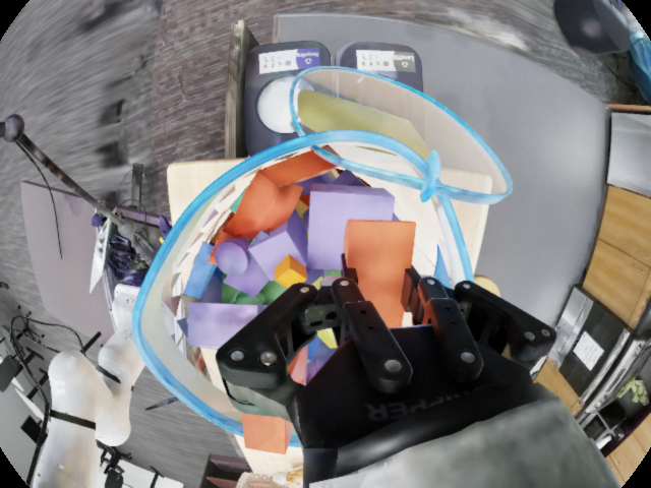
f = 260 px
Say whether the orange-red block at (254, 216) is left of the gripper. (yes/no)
yes
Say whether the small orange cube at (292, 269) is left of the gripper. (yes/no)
yes
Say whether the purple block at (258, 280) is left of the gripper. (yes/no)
yes
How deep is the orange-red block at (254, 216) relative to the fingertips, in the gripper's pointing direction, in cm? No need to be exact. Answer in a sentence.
The forward offset of the orange-red block at (254, 216) from the gripper's fingertips along the gripper's axis is 6 cm.
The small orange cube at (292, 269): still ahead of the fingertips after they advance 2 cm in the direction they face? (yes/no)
yes
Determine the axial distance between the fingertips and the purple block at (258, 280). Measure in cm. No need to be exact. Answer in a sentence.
Measured along the approach axis, the fingertips are short of the purple block at (258, 280) by 6 cm.
